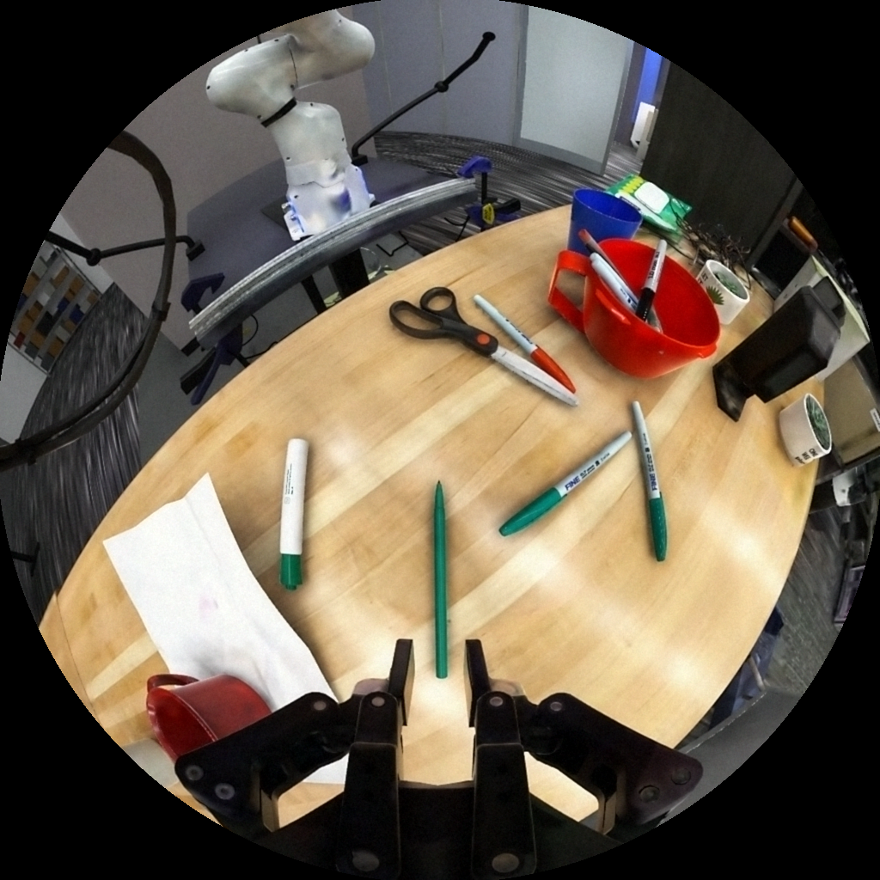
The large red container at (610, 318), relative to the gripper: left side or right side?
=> right
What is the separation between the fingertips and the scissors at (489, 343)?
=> 9.1 inches
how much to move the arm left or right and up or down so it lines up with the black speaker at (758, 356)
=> 11.9 inches to the right, then 6.9 inches up
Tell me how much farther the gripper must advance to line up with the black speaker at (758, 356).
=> 2.0 inches
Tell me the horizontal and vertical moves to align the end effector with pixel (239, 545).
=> 6.9 inches to the left, then 0.3 inches up
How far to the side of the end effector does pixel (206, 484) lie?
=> 6.4 inches to the left
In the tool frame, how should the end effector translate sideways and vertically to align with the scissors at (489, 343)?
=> 1.7 inches to the right, then 7.2 inches up
